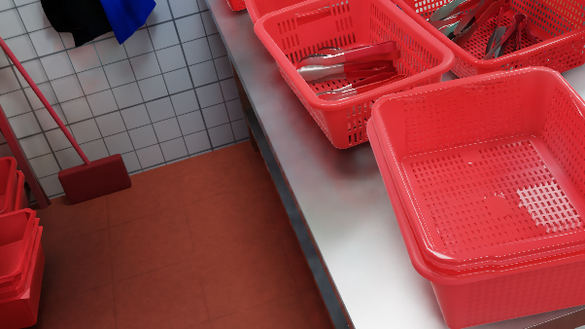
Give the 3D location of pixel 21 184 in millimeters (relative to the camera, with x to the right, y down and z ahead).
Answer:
(-999, 74, 2587)

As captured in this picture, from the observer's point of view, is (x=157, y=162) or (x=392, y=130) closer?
(x=392, y=130)

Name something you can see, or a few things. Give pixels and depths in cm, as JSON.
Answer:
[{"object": "nested red basket", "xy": [540, 96], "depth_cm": 128.7}]

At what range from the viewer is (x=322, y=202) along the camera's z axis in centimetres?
140.1

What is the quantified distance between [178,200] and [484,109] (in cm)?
167.5

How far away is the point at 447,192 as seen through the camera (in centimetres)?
124.1

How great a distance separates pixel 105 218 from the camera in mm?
2741

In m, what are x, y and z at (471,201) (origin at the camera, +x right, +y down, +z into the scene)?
(0.305, 0.062, 1.214)

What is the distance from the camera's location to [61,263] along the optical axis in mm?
2584

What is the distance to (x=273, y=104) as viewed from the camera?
170.2cm

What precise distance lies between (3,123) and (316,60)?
144.9 cm

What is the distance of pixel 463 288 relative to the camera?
3.342ft

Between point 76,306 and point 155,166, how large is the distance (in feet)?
2.408

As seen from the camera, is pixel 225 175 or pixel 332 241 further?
pixel 225 175

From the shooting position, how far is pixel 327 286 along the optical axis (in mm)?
2003

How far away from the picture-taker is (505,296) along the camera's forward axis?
105.4 centimetres

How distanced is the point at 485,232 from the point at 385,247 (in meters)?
0.197

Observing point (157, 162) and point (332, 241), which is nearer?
point (332, 241)
